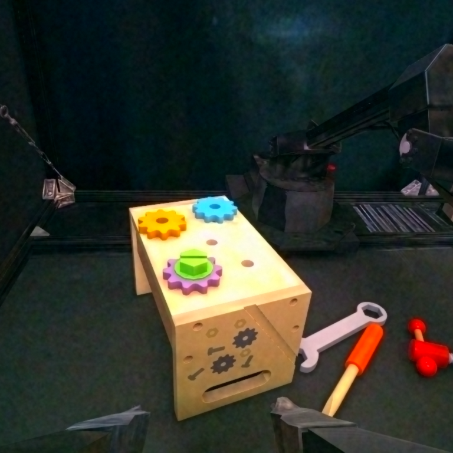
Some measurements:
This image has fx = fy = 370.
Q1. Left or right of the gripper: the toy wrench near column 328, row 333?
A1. right

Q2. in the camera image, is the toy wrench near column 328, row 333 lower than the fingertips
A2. no

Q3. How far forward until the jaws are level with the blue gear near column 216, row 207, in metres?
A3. 0.337

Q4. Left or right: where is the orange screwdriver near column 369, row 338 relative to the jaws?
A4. right

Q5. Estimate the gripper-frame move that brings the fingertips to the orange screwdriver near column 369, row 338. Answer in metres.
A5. 0.171 right, 0.090 down, 0.305 forward

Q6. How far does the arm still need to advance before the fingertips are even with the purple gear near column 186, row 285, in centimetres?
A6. 19.5

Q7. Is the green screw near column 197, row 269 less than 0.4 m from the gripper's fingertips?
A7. yes

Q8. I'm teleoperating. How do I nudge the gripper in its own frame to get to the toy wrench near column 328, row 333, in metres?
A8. 0.128 right, 0.090 down, 0.322 forward

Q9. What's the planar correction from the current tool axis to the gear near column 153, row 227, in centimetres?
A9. 7.2 left, 4.1 up

